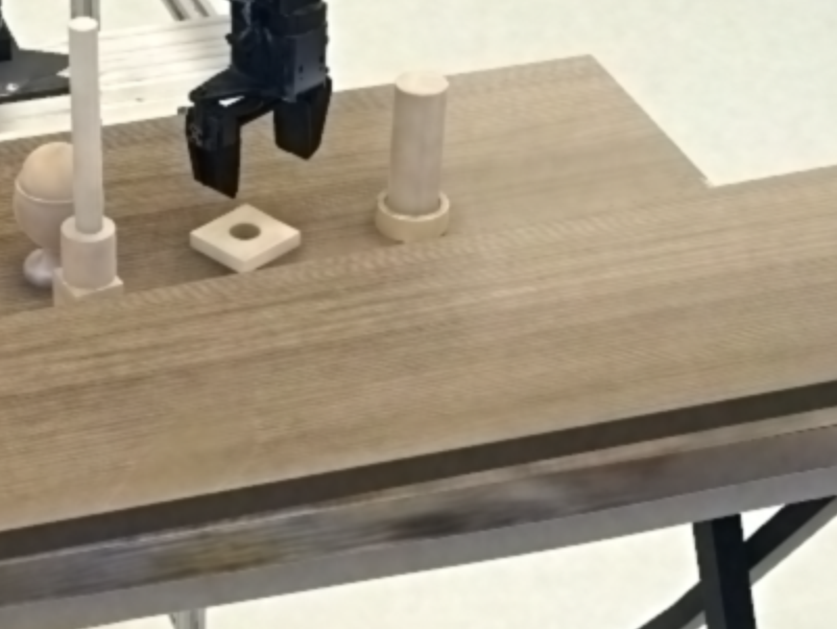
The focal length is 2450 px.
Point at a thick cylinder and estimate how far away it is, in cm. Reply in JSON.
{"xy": [405, 172], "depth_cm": 136.3}
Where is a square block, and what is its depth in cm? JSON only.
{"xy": [222, 239], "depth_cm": 136.9}
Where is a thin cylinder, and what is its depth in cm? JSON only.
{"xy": [86, 132], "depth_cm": 124.0}
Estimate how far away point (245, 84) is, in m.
1.29
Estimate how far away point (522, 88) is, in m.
1.52
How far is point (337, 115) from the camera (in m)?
1.50
